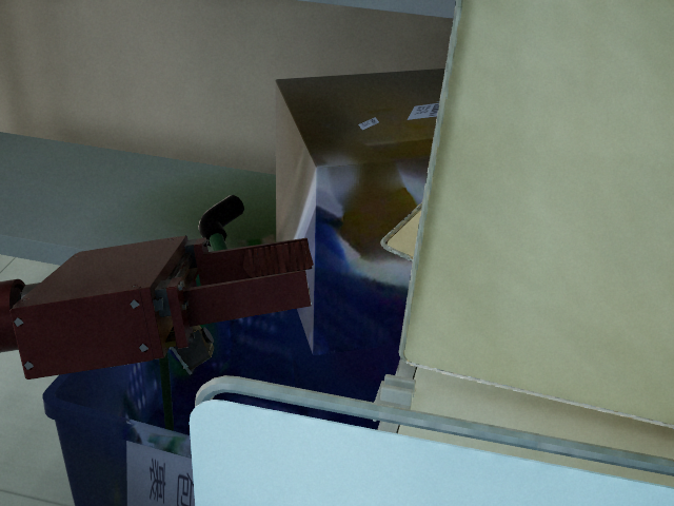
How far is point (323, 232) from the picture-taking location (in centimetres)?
153.0

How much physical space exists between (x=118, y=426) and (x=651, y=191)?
43.53 inches

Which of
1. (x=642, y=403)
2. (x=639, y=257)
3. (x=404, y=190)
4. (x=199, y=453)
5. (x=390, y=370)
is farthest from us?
(x=390, y=370)

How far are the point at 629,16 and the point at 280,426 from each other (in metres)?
0.361

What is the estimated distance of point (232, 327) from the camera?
1.882 meters

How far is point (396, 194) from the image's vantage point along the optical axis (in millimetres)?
1524

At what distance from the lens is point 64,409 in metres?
1.509

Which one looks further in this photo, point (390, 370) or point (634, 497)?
point (390, 370)

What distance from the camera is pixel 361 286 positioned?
63.21 inches

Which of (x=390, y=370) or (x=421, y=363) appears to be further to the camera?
(x=390, y=370)

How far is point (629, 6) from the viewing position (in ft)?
1.652

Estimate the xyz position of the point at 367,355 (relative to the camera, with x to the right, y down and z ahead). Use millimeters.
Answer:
(56, 191, 1809)

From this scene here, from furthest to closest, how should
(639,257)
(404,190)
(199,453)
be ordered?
(404,190) → (639,257) → (199,453)

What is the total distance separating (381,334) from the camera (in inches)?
65.86

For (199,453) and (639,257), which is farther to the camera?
(639,257)

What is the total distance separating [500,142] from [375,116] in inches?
42.18

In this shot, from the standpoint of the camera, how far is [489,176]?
578 mm

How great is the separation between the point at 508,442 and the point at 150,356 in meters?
0.375

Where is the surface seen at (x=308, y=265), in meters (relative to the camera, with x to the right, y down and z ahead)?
(-0.021, 0.009, 0.688)

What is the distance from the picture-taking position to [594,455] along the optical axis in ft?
0.719

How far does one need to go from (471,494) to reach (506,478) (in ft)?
0.034

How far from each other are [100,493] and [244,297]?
1145mm

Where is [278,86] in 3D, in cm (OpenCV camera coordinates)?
(-10.3, -29.3, 171.2)
